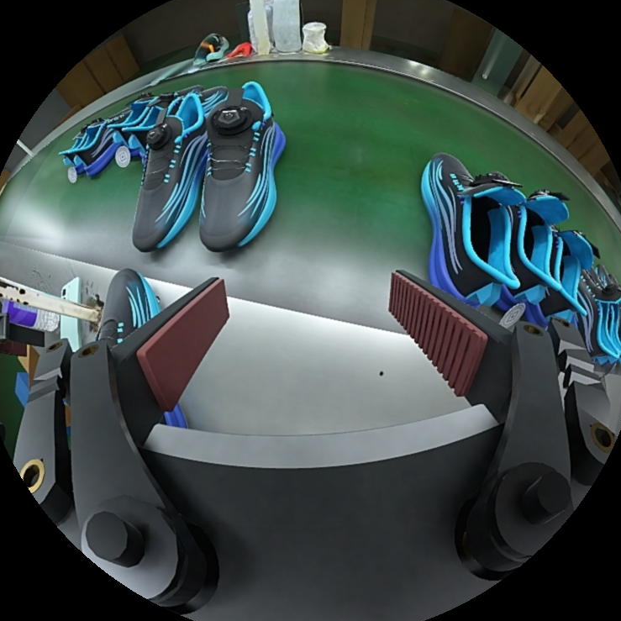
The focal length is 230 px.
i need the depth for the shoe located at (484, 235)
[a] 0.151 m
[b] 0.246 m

b

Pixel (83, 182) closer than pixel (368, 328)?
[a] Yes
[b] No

b

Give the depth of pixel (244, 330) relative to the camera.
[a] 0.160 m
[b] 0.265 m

b

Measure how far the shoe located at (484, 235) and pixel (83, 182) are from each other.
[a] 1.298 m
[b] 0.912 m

b

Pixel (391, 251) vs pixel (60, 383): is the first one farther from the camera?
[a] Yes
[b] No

a

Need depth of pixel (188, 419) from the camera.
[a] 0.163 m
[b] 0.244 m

b

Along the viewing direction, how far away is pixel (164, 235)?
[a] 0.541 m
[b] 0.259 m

b

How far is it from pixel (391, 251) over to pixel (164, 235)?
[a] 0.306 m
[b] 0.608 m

a

